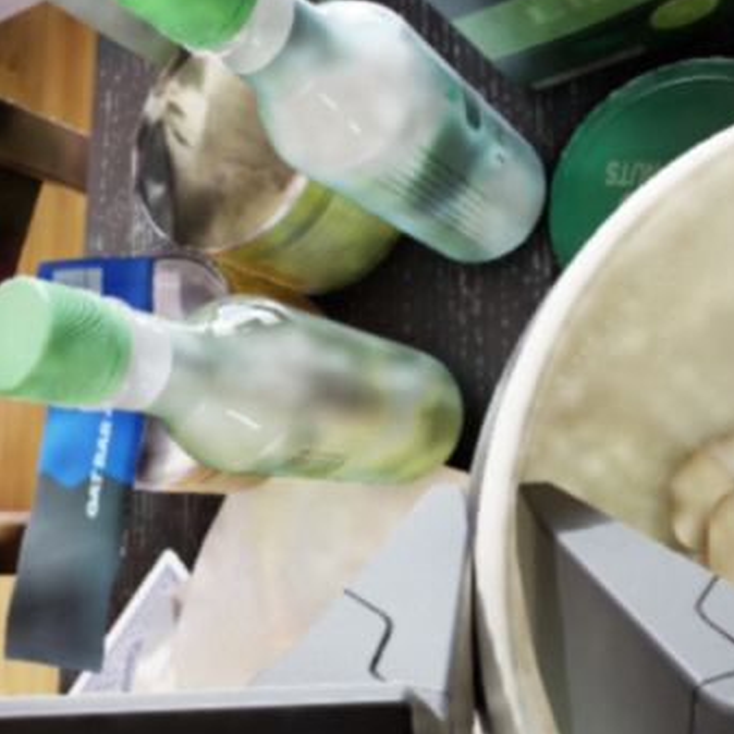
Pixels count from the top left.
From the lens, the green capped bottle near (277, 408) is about 8.5 inches away.
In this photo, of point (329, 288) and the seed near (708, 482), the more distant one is point (329, 288).
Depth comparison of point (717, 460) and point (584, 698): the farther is point (717, 460).
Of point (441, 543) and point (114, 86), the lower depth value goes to point (441, 543).
